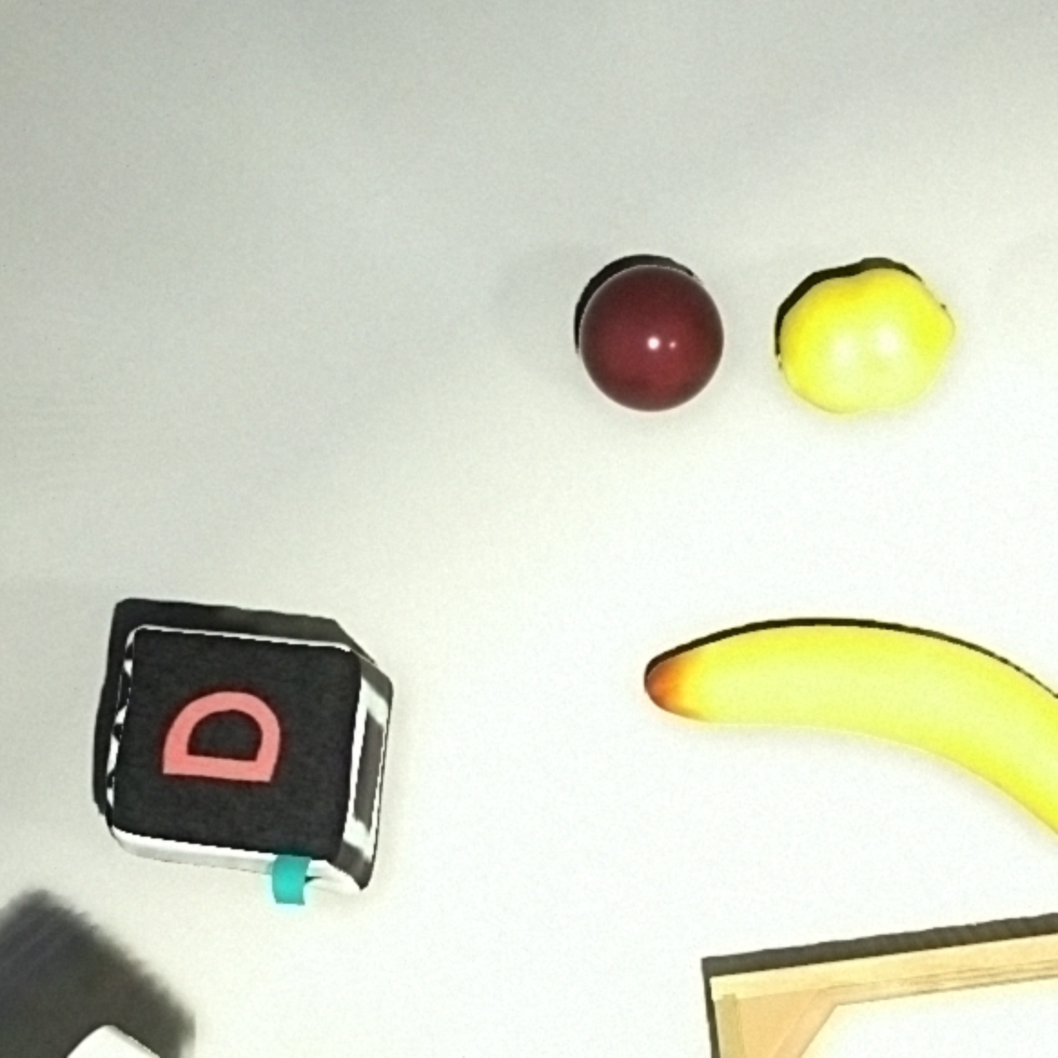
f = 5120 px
Jaw opening for the yellow lemon near <868, 362>?
=> 0.2 feet
Does the maroon plum near <659, 331> stretch wider than 0.2 feet?
=> Nope
Let me know the depth of the maroon plum near <659, 331>.
=> 5.8 feet
